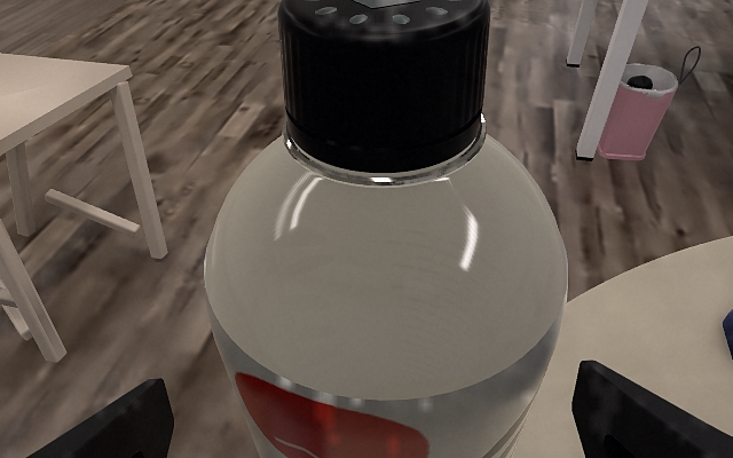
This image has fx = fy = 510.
Of the point at <639, 214> and the point at <402, 439>, the camera is farther from the point at <639, 214>.
The point at <639, 214> and the point at <307, 456> sit about 157.2 cm from each other.
Seen from the camera, the point at <17, 289> lies at a depth of 101.9 cm.
In camera coordinates, the point at <307, 456> has a depth of 9.2 cm.
The distance between the lens and the point at <620, 252> is 134.3 cm.
Between the point at <109, 384> and the point at <550, 140>, the more distant from the lens is the point at <550, 140>.
